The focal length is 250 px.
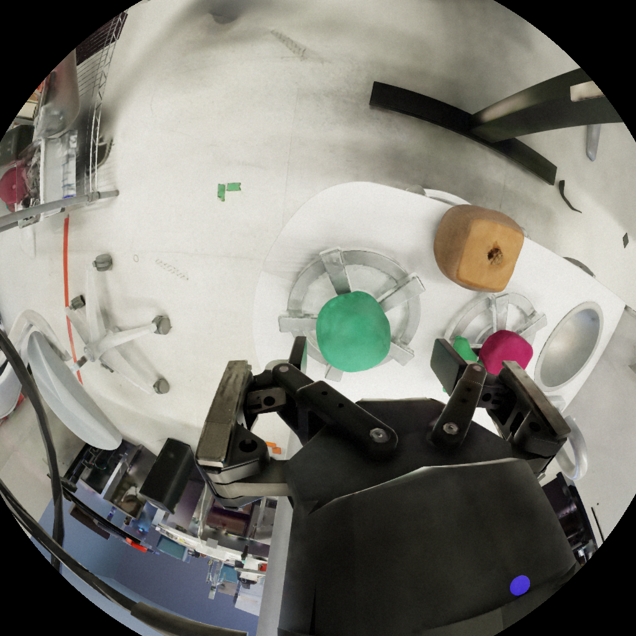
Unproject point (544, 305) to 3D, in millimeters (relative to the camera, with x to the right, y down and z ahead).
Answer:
(276, -15, 217)

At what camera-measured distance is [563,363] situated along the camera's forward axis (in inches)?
11.15

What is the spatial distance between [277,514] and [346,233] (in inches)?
10.35

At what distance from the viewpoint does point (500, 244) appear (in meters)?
0.149

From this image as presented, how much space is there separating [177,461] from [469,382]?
1587 mm

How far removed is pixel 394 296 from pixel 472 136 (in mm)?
601

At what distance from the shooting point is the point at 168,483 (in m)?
0.996

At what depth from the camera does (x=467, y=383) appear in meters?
0.093

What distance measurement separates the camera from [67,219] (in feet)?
2.104

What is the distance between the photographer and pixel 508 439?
77mm

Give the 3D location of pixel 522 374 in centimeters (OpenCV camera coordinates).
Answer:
(10.4, 2.8, 9.5)

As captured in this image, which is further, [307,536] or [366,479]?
[366,479]

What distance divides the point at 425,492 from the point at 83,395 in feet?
2.710

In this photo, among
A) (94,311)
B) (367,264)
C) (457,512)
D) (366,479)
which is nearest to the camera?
(457,512)

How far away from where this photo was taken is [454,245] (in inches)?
6.48

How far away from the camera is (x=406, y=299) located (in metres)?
0.207

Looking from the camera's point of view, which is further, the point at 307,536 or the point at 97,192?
the point at 97,192
